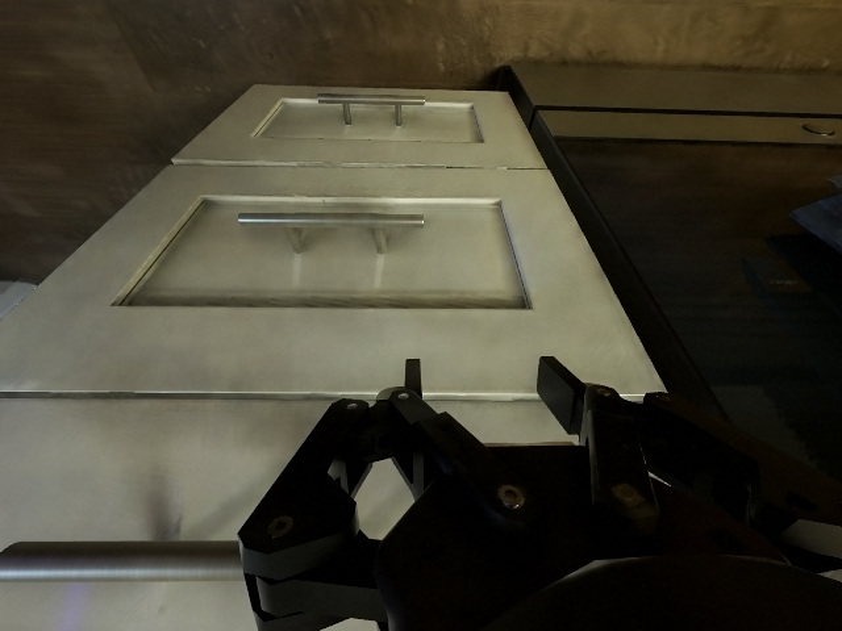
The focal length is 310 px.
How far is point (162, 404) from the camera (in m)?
0.183
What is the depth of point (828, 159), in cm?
37.0
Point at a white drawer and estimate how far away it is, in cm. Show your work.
Pixel: (444, 136)
Edges: (210, 124), (526, 128)
Size in pixels = sqrt((526 - 210)**2 + (128 - 124)**2) = 316 px
True size ~ 44.7 cm
Depth = focal length * true size / size in pixels = 310 * 44.7 / 316 = 43.9 cm
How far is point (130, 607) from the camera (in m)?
0.128
